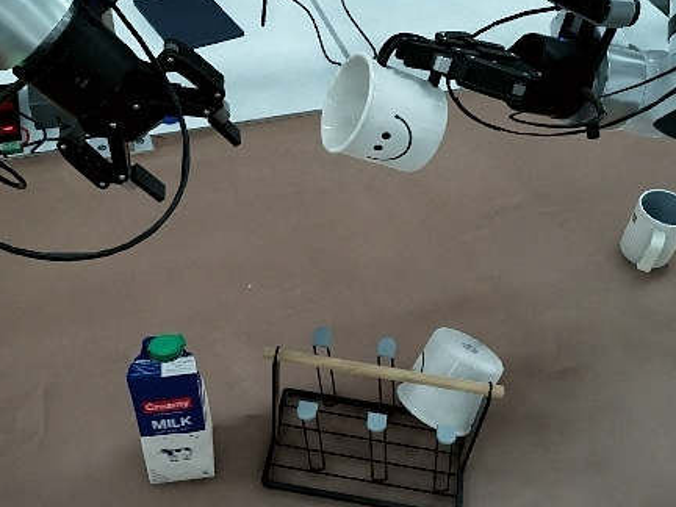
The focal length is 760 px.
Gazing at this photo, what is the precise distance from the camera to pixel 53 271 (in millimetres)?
1075

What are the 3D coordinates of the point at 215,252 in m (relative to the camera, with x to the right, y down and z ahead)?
(-0.182, -0.001, 1.120)

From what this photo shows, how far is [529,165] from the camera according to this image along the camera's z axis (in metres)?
1.307

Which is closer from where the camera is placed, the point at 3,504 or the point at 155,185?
the point at 155,185

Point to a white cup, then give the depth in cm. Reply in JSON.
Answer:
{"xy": [365, 118], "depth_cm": 65.7}

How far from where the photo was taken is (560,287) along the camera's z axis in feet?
3.667

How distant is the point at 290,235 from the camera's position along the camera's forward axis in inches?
45.43

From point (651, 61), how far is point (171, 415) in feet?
1.942

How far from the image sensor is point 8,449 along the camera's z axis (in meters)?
0.885

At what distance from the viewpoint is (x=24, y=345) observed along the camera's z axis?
0.987 m

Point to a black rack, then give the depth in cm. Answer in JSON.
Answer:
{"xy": [376, 421], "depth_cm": 77.1}

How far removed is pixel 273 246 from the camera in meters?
1.136

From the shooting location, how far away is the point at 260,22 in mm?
1576

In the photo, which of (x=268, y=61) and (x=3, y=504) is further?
(x=268, y=61)

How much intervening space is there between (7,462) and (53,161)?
1.757ft

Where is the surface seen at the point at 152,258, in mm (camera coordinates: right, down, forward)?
(-270, 8, 1103)

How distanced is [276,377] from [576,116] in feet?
1.342

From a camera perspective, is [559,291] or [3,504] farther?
[559,291]

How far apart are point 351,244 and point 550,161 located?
41.3 centimetres
